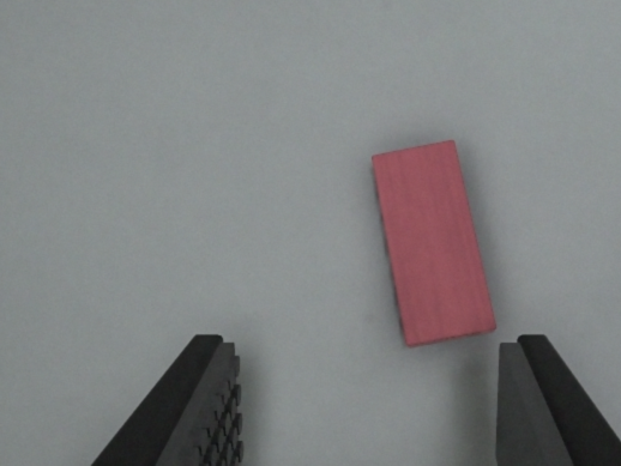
From the tips of the fingers, how far is it to the pink domino at x=404, y=185?
Answer:
Approximately 2.2 inches.
Identify whether the spot at pixel x=107, y=437 is left or right of the gripper in the image.
Answer:
Left.
Compute the depth of the spot at pixel x=356, y=167 in camera coordinates.
Answer:
Approximately 6.5 inches.
Forward gap along the approach axis between gripper tips and the spot at pixel x=107, y=437?
Answer:
Approximately 1.3 inches.
